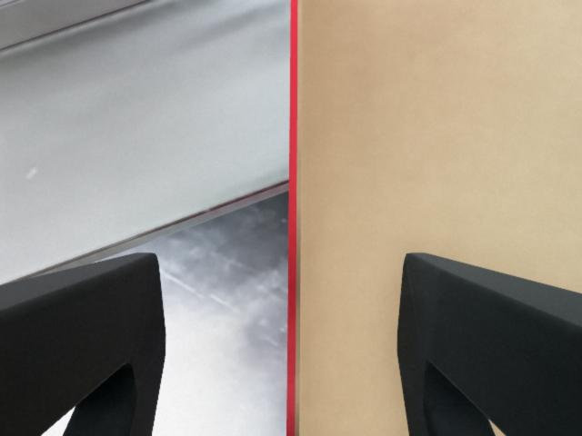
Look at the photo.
camera depth of the spot at pixel x=527, y=216 (inches): 4.5
the spot at pixel x=95, y=148–the spot at pixel x=20, y=49 distance (inches): 3.8
distance from camera to the spot at pixel x=20, y=49 (inches): 16.8
